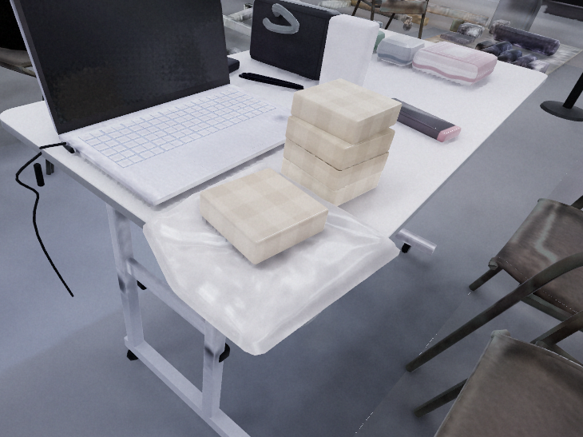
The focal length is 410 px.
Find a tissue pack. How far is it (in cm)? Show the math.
Location: (460, 62)
Edge pixels: (415, 52), (491, 73)
Size in pixels = √((491 − 415)² + (73 − 52)²) = 79 px
True size ≈ 19.7 cm
Distance = focal length × true size ÷ size in pixels = 410 × 19.7 ÷ 79 = 102.2 cm
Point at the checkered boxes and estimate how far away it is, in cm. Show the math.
Location: (327, 104)
Edge pixels: (296, 91), (387, 127)
Size in pixels = √((387 − 296)² + (127 − 91)²) = 98 px
True size ≈ 12.3 cm
Distance = focal length × true size ÷ size in pixels = 410 × 12.3 ÷ 98 = 51.5 cm
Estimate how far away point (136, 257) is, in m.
1.387
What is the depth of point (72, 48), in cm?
56.9
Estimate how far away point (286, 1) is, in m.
0.870
